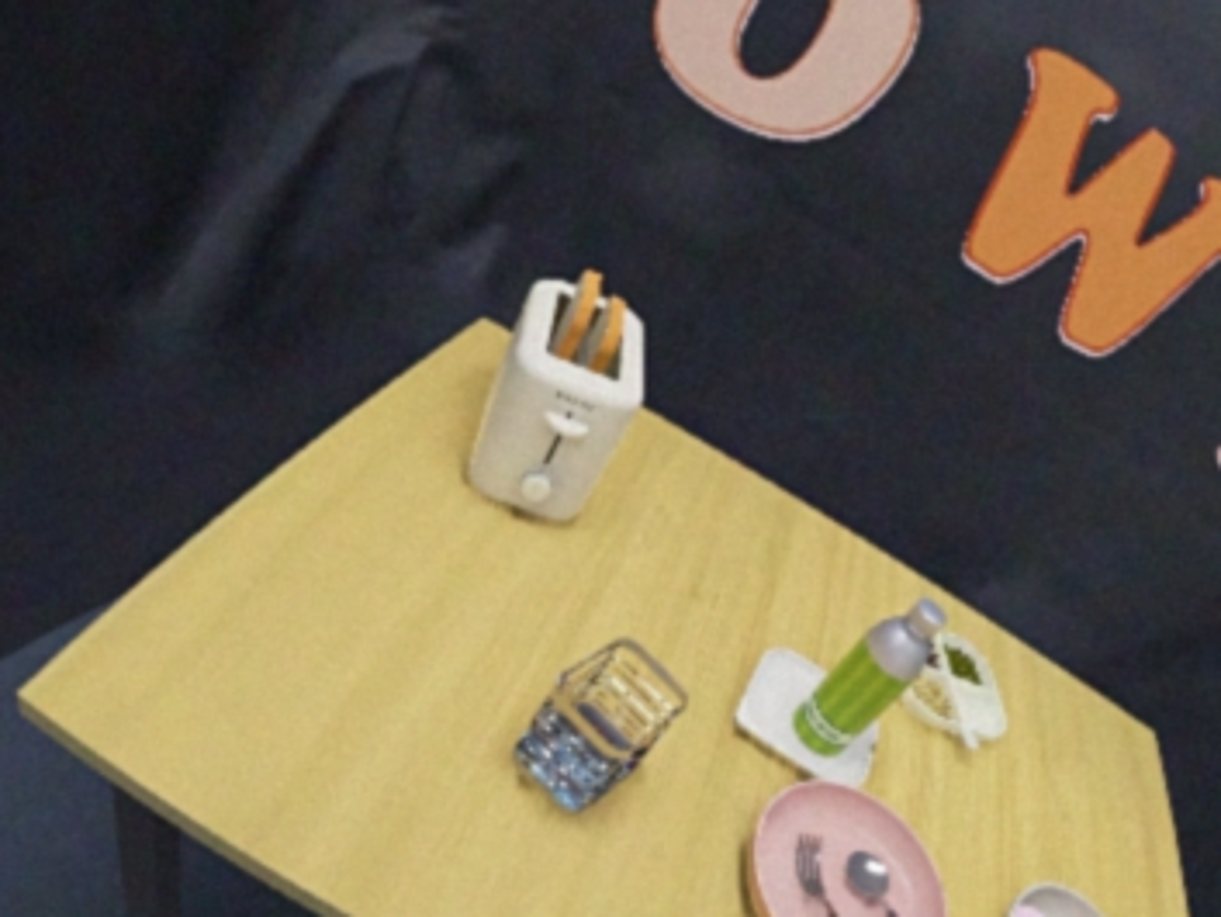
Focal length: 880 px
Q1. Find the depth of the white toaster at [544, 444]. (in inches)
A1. 31.9 inches

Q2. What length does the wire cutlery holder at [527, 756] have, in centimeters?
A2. 13.4 centimeters

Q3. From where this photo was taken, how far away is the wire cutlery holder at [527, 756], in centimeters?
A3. 66.1 centimeters

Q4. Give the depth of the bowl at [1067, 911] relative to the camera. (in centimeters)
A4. 77.1 centimeters

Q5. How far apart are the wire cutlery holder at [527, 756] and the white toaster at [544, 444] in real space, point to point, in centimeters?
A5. 29.9 centimeters

